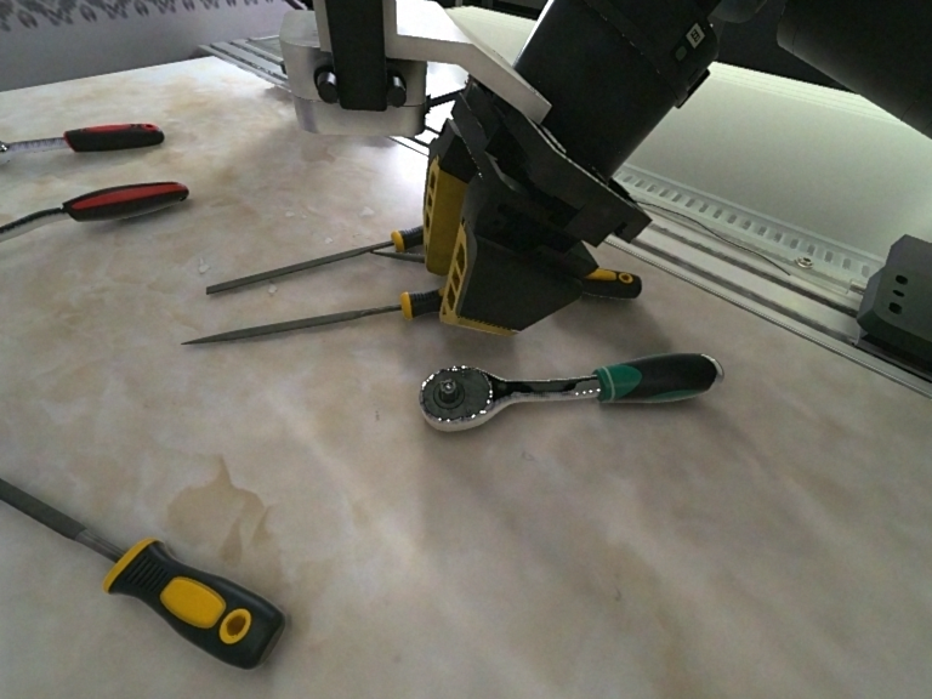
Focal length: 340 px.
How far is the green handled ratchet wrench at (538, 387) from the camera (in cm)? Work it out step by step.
True span ≈ 14.5 cm
Edge pixels: (420, 403), (720, 365)
Apparent span = √((720 - 420)² + (403 - 365)²) = 302 px
Depth = focal length · true span / apparent span = 340 · 14.5 / 302 = 16.3 cm
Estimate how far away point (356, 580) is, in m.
0.124
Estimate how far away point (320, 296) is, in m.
0.209
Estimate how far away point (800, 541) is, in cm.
13.8
